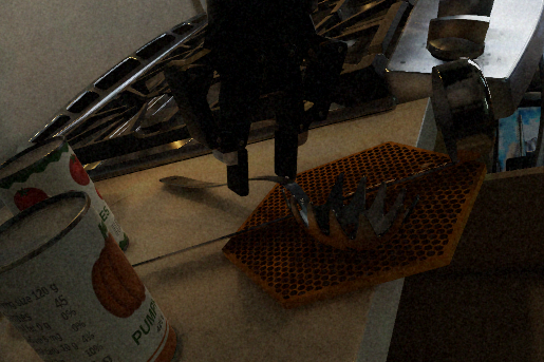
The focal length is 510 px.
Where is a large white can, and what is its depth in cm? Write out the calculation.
Location: (100, 316)
Edge pixels: (26, 341), (133, 269)
Size in pixels = √((133 − 26)² + (341 − 269)²) = 129 px
Real size ≈ 7.0 cm
Depth = focal length × real size / size in pixels = 510 × 7.0 / 129 = 27.7 cm
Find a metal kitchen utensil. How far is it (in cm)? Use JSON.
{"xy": [464, 82], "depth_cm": 31.5}
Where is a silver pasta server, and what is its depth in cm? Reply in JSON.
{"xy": [373, 220], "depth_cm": 33.1}
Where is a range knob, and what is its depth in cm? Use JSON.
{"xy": [472, 32], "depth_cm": 47.2}
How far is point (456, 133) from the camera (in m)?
0.32
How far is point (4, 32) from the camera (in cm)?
84.5
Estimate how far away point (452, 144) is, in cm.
37.3
